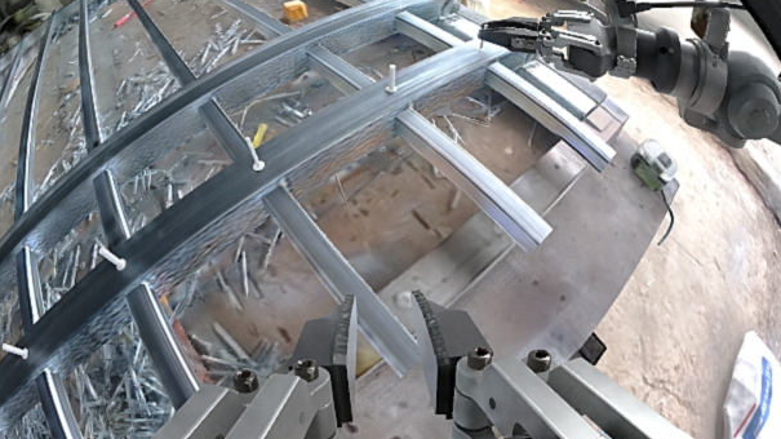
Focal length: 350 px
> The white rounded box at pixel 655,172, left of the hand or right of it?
right
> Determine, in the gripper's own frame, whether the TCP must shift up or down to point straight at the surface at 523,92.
up
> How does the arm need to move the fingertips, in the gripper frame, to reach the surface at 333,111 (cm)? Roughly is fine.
left 3 / up 10 / forward 15
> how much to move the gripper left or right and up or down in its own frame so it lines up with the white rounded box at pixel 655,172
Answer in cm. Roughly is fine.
right 34 / up 7
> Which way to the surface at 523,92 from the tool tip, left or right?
right
